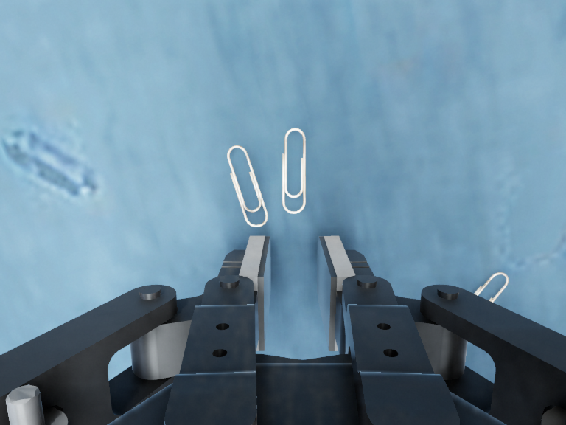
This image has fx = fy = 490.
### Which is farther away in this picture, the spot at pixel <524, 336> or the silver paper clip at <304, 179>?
The silver paper clip at <304, 179>.

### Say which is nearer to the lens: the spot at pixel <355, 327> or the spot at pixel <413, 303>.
The spot at pixel <355, 327>.

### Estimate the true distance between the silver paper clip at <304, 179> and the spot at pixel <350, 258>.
2.9 centimeters.

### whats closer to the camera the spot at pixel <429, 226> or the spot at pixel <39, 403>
The spot at pixel <39, 403>.

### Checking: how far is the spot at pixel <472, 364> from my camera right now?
17.9 centimeters.

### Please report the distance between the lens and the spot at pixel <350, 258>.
15.2 centimeters.

